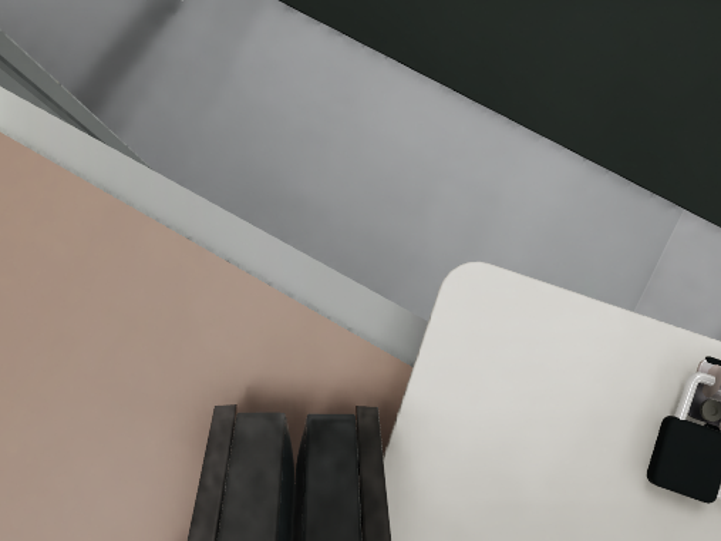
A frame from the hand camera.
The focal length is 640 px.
Sighting down the gripper, is the spot at pixel (168, 254) within 1.9 cm of that line?
1) No
2) Yes
1) No
Sighting down the gripper, is the spot at pixel (600, 380) within 5 cm of that line?
1) No
2) Yes
1) No
How far forward of the tool tip is the spot at pixel (600, 380), along the tool axis?
1.2 cm.
